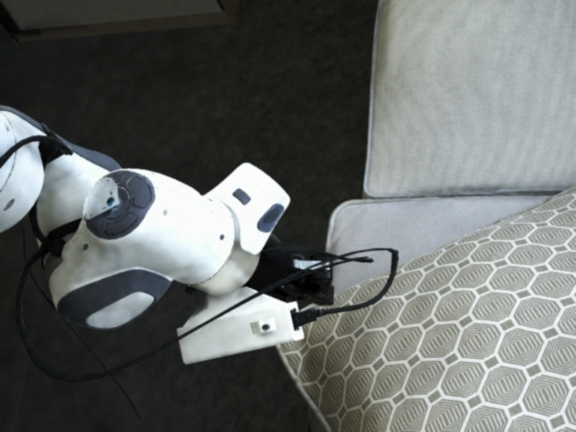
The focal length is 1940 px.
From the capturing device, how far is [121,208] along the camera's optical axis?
1.776 meters

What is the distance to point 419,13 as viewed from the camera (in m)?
2.413

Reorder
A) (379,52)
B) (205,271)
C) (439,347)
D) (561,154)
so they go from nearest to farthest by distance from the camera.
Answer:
1. (205,271)
2. (439,347)
3. (561,154)
4. (379,52)

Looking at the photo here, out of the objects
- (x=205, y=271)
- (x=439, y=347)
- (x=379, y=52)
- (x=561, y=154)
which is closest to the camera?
(x=205, y=271)

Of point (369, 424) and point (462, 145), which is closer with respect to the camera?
point (369, 424)

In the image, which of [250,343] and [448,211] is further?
[448,211]

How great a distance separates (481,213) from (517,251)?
0.701ft

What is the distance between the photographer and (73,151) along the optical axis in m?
1.868

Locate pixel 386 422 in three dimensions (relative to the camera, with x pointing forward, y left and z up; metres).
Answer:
(1.948, -0.099, -0.207)

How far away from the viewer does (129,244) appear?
5.832ft

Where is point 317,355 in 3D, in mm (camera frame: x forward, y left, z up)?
(2100, -32, -151)

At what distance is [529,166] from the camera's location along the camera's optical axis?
7.438ft

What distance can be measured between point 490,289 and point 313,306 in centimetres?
25.7

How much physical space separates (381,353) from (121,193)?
14.99 inches

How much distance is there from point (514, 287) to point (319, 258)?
0.670 feet

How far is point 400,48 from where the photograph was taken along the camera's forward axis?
240.0 cm

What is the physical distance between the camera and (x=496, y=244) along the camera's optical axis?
2.068m

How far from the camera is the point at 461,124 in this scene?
7.591 feet

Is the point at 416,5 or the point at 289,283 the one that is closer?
the point at 289,283

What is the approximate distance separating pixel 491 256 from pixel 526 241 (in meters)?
0.044

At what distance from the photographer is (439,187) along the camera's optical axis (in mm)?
2292

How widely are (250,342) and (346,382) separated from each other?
19.3cm

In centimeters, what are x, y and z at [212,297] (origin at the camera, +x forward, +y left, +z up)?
(191.2, 7.4, -8.0)
